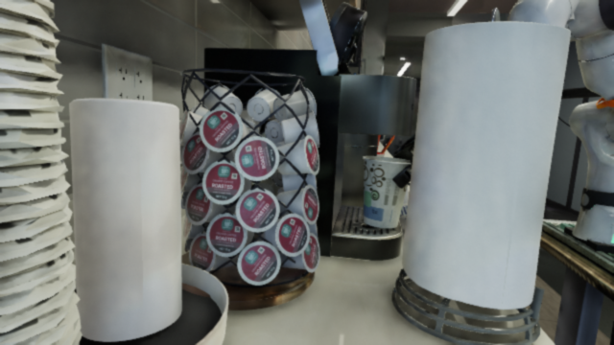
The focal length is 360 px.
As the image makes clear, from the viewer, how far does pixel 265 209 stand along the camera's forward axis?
16.44 inches

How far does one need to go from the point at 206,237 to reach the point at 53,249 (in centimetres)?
21.5

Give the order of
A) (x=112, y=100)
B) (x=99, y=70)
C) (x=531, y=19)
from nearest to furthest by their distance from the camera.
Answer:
(x=112, y=100) < (x=99, y=70) < (x=531, y=19)

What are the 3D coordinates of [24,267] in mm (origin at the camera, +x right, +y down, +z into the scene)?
(-152, 51, 195)

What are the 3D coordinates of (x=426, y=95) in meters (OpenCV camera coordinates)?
(0.133, -0.086, 0.402)

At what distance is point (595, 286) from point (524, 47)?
833 mm

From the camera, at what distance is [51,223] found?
20.9 centimetres

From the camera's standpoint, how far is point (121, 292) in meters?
0.31

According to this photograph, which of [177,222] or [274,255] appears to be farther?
[274,255]

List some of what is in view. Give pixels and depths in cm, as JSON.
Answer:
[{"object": "coffee pod", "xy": [309, 194], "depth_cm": 45.8}, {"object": "paper towel holder", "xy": [531, 312], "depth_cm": 38.4}, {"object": "paper towel roll", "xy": [487, 250], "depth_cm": 36.5}, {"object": "paper cup", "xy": [384, 207], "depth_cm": 60.9}, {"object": "pod carousel", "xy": [214, 147], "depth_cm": 39.9}]

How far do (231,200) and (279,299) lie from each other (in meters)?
0.13

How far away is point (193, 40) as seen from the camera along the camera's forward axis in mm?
823

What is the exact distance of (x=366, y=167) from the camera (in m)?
0.62

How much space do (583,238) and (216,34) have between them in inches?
45.18

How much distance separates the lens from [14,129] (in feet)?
0.61

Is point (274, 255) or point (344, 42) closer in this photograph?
point (274, 255)

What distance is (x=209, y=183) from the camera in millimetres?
412

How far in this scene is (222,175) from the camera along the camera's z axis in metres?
0.41
